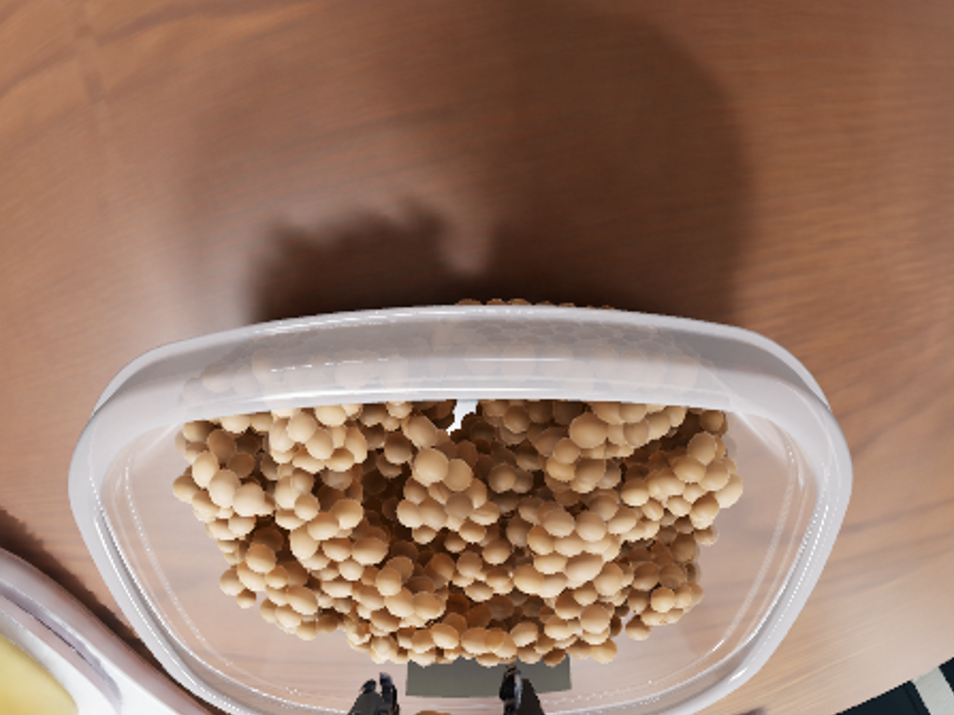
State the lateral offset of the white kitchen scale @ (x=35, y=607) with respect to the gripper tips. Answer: Left 20.8 cm.
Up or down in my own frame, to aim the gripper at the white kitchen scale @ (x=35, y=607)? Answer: Down.
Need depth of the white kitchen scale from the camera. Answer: About 18.9 cm.
